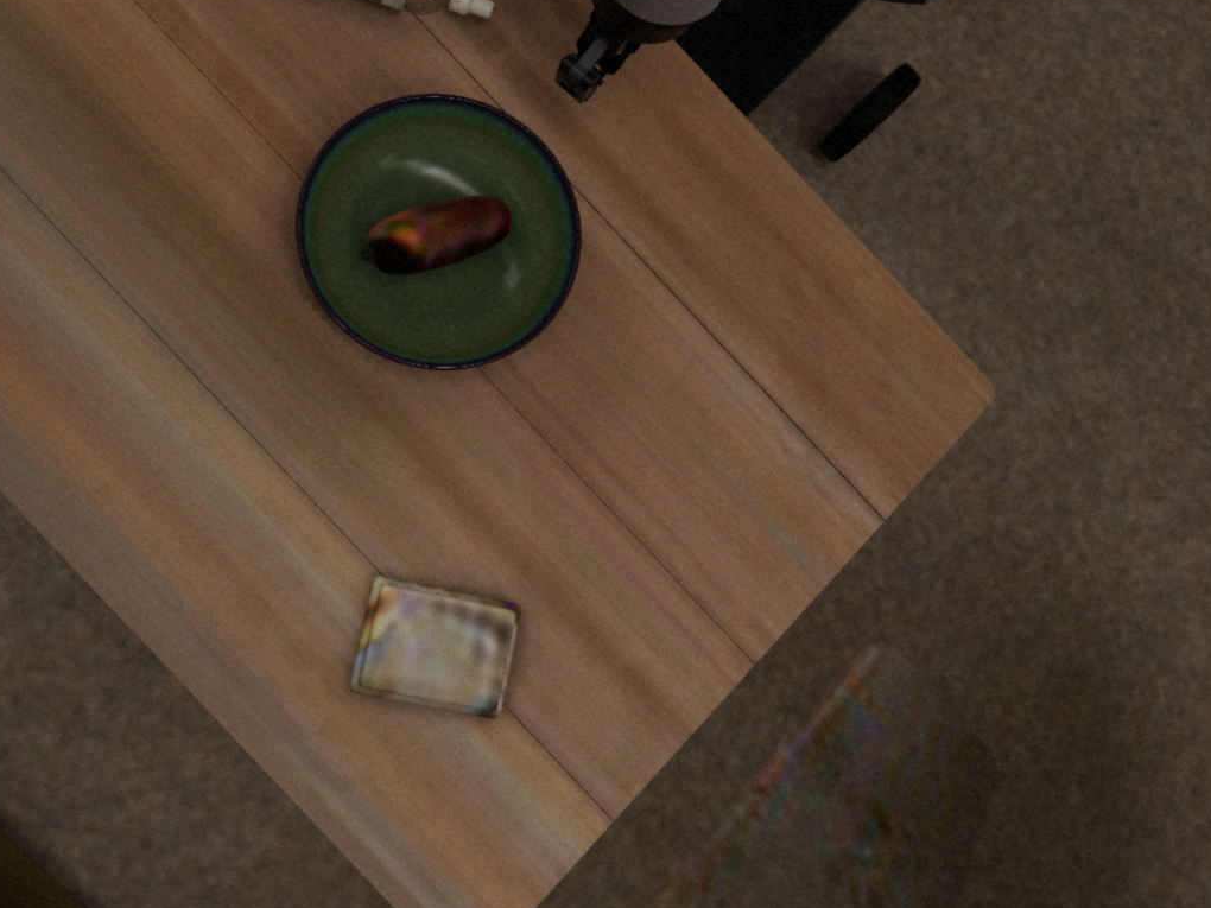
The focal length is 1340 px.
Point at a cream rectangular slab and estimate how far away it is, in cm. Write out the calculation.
Location: (423, 634)
Endpoints: (361, 633), (511, 663)
Size in pixels = √((511 − 361)² + (663 − 633)²) = 153 px
True size ≈ 10.8 cm
Depth = focal length × true size ÷ size in pixels = 1340 × 10.8 ÷ 153 = 94.6 cm
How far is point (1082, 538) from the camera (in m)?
1.58
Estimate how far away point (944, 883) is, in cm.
146.0
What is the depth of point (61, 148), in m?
0.95
